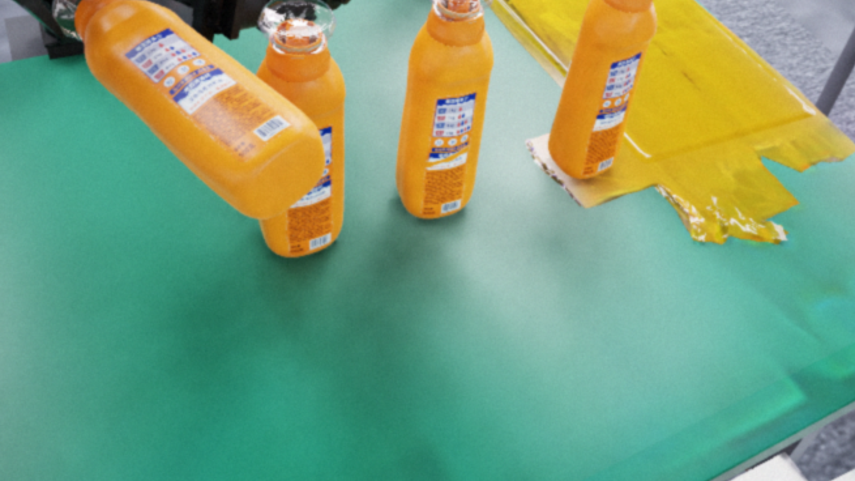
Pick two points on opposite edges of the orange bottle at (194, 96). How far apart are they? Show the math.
True span ≈ 8.6 cm
Endpoints: (159, 139), (229, 55)
Span in the image = √((229 - 159)² + (139 - 55)²) = 109 px
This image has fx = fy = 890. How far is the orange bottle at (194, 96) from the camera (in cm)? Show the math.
Depth = focal length · true span / span in the image = 890 · 8.6 / 109 = 70.2 cm
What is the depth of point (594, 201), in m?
1.050
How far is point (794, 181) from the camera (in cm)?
112.9
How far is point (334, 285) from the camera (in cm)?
91.0
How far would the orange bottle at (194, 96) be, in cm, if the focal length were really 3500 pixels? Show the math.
Depth = focal length · true span / span in the image = 3500 · 8.6 / 109 = 276.1 cm
